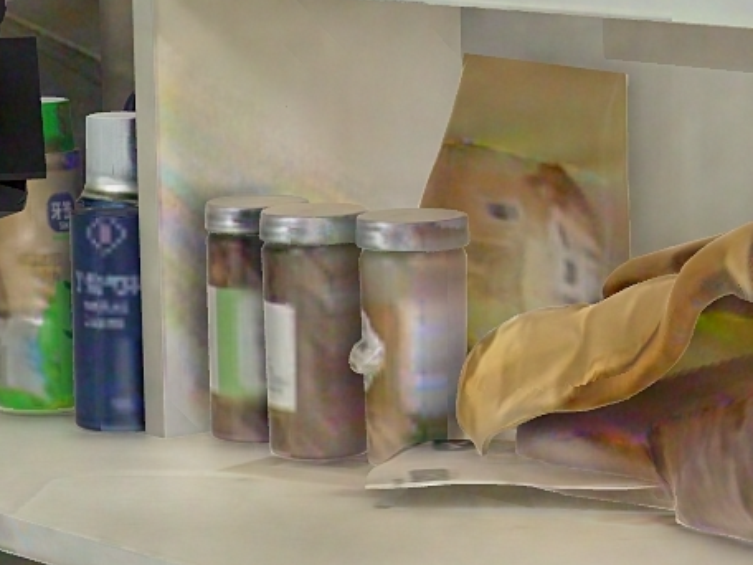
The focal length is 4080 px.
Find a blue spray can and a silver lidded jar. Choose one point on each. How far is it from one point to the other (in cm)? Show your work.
Blue spray can: pixel (116, 248), depth: about 209.7 cm
Silver lidded jar: pixel (421, 400), depth: about 198.6 cm
Difference across the image: about 16.8 cm
Depth difference = 209.7 - 198.6 = 11.1 cm
Distance = sqrt(difference across the image^2 + depth difference^2) = sqrt(16.8^2 + 11.1^2) = 20.1 cm
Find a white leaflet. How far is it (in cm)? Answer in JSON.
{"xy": [428, 466], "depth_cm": 192.3}
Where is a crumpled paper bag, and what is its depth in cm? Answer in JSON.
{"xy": [648, 319], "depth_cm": 184.9}
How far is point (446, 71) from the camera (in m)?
2.181
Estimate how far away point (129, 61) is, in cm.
240.1
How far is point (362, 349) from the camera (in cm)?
199.8
